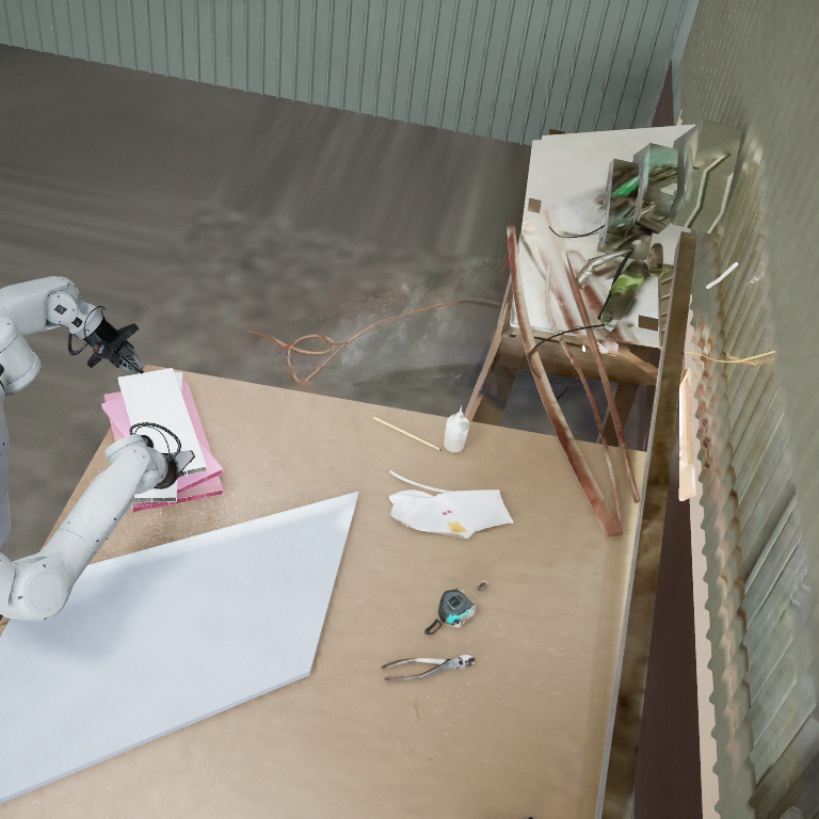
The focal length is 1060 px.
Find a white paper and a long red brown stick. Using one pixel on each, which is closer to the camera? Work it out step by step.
White paper: pixel (452, 513), depth ≈ 243.7 cm
Long red brown stick: pixel (551, 410), depth ≈ 271.0 cm
Compare the depths: 243.7 < 271.0
Answer: white paper
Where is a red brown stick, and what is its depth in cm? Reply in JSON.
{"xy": [616, 422], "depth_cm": 270.0}
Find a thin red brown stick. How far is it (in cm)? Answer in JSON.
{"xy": [582, 378], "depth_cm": 280.0}
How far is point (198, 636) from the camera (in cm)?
211.4
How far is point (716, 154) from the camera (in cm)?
313.2
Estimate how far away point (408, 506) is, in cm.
243.6
